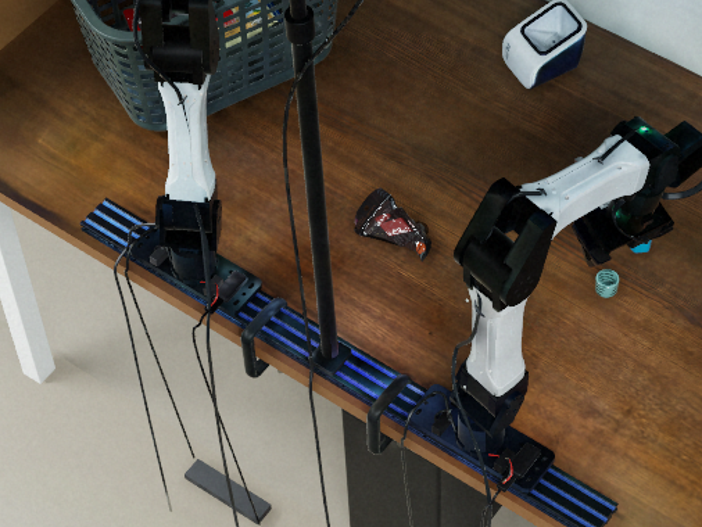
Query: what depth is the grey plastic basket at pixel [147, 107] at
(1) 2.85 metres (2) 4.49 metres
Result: 1
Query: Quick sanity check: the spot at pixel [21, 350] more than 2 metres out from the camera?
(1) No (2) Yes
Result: 2
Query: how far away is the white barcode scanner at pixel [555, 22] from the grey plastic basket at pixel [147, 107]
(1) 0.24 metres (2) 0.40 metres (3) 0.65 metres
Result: 3
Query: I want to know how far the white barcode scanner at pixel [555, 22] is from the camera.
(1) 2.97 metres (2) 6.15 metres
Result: 1
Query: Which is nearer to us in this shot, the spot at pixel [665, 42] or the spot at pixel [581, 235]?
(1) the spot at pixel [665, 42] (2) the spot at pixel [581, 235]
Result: 2
